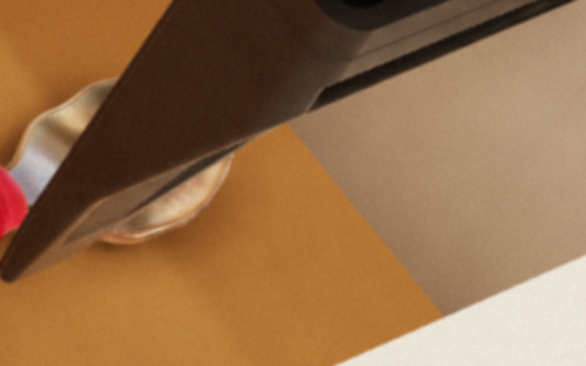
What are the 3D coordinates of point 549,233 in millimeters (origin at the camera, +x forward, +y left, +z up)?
(366, -47, -9)

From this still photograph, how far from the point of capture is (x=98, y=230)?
0.29 meters

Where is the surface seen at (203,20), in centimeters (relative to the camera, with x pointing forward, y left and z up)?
(24.1, 1.1, 1.9)

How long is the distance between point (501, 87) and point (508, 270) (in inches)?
1.35

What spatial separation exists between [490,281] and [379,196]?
0.03 metres

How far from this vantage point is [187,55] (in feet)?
0.81

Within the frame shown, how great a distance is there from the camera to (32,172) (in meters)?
0.34

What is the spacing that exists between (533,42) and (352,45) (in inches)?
5.37

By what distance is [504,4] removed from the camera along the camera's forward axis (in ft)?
0.83

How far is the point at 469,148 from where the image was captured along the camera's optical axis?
373 mm

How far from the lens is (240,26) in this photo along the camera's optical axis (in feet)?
0.78

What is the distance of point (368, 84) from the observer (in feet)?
0.94

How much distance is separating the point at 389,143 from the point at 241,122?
5.67 inches

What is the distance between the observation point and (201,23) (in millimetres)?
241

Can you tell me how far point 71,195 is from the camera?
27.2cm

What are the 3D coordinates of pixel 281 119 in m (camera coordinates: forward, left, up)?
(0.239, 0.001, 0.008)

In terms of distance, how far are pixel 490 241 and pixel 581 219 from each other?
21 millimetres
